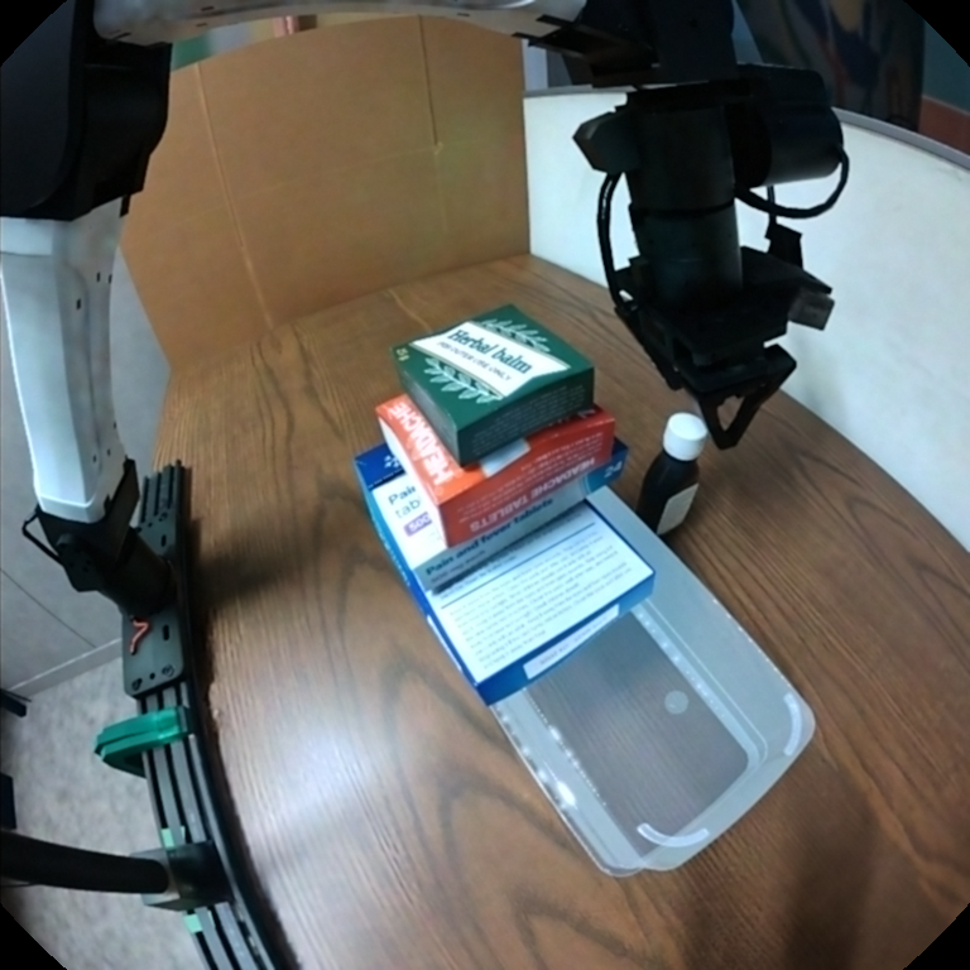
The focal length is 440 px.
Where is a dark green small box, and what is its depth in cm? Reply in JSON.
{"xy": [481, 375], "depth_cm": 15.9}
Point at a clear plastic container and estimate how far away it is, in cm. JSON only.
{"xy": [647, 739], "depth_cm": 16.7}
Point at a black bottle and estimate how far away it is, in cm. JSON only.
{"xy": [668, 478], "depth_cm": 30.8}
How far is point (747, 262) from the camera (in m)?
0.204
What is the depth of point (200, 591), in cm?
34.9
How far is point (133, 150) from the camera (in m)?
0.115
